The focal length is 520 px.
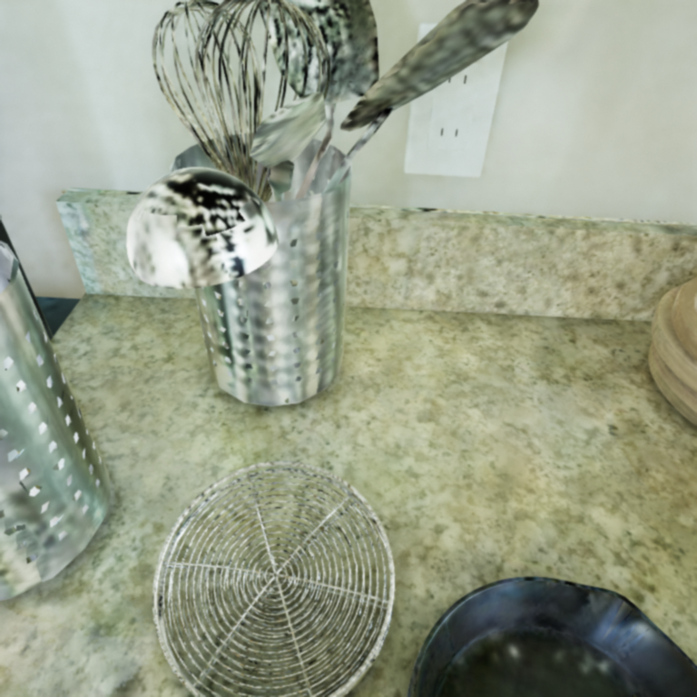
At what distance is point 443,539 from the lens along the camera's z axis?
0.343m

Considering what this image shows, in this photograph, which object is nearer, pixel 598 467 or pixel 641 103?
pixel 598 467

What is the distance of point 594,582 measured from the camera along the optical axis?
1.068 feet

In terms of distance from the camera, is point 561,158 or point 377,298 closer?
point 561,158

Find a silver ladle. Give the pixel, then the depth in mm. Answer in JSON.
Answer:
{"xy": [209, 246], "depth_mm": 198}

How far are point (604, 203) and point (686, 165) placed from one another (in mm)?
69

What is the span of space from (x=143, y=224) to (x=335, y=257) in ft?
0.579

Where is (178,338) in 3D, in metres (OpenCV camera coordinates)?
(-0.159, -0.010, 0.486)

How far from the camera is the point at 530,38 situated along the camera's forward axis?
395 millimetres

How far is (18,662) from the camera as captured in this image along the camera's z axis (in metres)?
0.279

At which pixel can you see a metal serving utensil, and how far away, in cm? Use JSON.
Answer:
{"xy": [284, 124], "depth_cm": 20.6}

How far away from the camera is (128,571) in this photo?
0.319 metres

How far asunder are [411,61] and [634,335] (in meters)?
0.373

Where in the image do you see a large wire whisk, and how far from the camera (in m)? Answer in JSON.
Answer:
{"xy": [293, 12], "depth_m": 0.286}

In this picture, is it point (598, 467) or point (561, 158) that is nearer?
point (598, 467)

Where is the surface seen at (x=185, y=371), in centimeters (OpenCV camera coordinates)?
(-14.2, 2.0, 45.2)

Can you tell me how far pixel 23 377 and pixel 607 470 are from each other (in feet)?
1.266

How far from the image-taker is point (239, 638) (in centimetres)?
29.3

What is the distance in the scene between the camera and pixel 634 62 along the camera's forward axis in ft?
1.321

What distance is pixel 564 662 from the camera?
0.937 ft
